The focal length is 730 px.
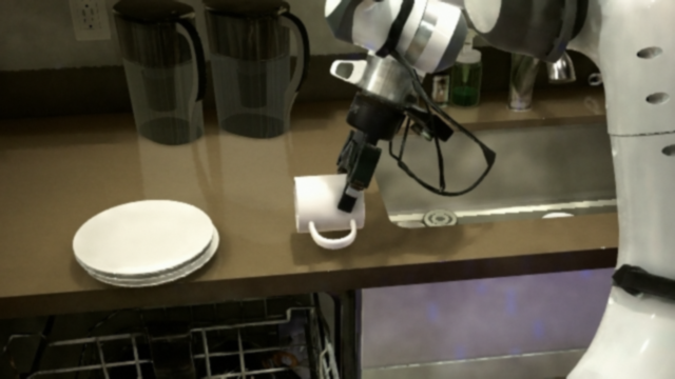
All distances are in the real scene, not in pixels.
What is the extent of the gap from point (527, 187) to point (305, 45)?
1.990 feet

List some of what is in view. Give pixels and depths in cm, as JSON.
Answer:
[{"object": "water pitcher", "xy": [162, 86], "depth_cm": 136.3}, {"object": "white plate", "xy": [136, 241], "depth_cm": 108.4}, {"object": "white mug", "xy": [317, 213], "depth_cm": 103.8}, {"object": "dishwasher rack", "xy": [171, 348], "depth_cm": 120.5}]

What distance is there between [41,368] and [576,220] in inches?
40.80

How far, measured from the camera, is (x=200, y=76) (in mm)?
1328

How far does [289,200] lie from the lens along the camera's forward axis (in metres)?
1.245

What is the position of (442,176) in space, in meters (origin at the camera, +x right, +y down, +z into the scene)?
(0.154, -0.019, 1.072)

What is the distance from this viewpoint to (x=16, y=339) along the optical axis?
1.289 m

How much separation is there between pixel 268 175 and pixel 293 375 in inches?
20.04

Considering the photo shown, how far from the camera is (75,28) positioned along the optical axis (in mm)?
1473

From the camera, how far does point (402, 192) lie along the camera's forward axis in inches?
62.11

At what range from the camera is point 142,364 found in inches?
66.69

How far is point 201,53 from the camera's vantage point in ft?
4.305

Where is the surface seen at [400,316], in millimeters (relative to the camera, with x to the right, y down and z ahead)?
(98, 198, 1143)

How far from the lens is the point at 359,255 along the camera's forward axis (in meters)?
1.102

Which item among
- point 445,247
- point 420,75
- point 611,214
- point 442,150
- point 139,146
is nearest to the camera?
point 420,75

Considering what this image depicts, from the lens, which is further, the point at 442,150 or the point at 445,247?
the point at 442,150

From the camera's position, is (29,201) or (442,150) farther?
(442,150)

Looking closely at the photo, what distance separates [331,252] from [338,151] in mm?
341
